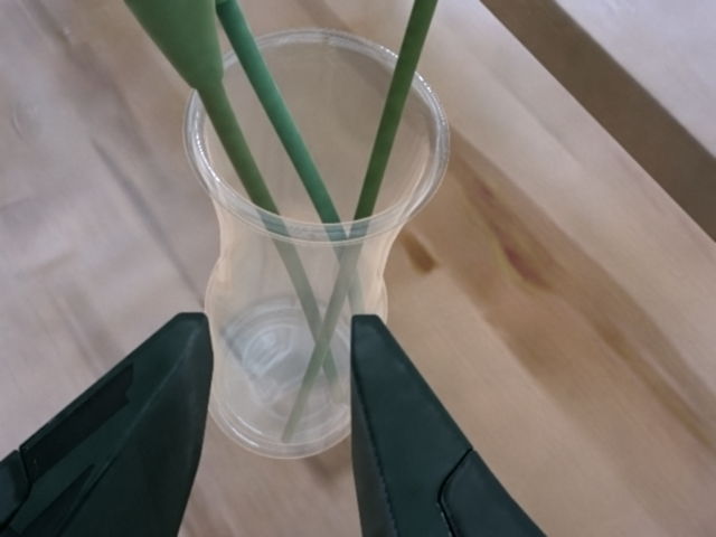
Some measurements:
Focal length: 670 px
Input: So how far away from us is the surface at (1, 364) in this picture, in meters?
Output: Maybe 0.227 m.
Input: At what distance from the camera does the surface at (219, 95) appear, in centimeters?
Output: 10.8 cm.
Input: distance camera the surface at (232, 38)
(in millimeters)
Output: Looks like 113 mm.
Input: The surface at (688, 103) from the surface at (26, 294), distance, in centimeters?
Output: I get 21.8 cm.
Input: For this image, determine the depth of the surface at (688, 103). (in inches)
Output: Looks like 4.7 in.
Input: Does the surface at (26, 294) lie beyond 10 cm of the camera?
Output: yes
